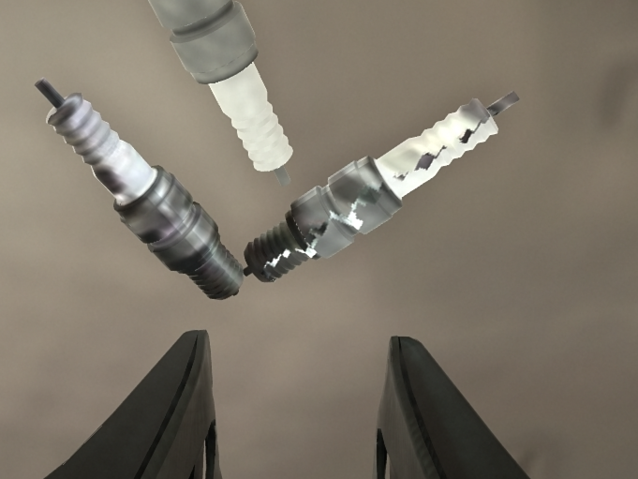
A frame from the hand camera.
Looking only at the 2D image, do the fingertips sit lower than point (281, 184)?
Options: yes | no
yes
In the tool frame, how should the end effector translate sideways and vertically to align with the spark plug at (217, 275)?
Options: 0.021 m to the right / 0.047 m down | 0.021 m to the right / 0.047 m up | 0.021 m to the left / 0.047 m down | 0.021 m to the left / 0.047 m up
0.021 m to the left / 0.047 m down
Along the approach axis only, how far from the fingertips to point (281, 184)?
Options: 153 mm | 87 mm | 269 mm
87 mm
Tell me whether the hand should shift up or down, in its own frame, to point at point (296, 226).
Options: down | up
down
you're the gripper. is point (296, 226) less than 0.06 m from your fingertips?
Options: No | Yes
No
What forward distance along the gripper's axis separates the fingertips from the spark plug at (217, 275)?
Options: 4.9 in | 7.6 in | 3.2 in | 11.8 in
3.2 in
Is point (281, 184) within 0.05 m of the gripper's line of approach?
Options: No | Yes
Yes
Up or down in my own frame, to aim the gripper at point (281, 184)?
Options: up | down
down
